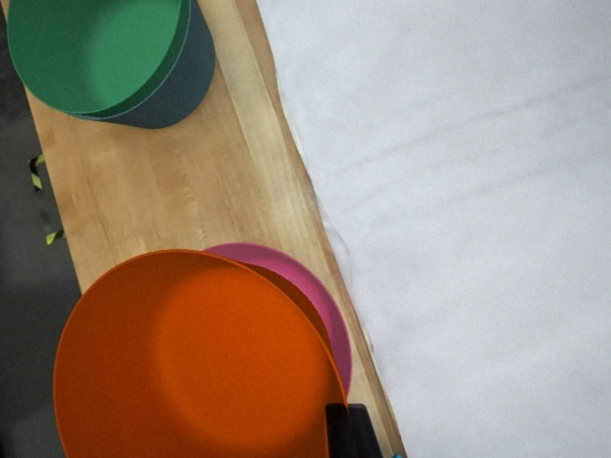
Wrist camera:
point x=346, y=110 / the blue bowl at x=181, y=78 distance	10.5cm
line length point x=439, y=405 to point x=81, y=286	28.1cm
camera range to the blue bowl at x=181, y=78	17.0cm
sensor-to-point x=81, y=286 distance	22.8cm
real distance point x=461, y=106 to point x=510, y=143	3.6cm
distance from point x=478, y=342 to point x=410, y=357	4.1cm
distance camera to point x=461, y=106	16.9cm
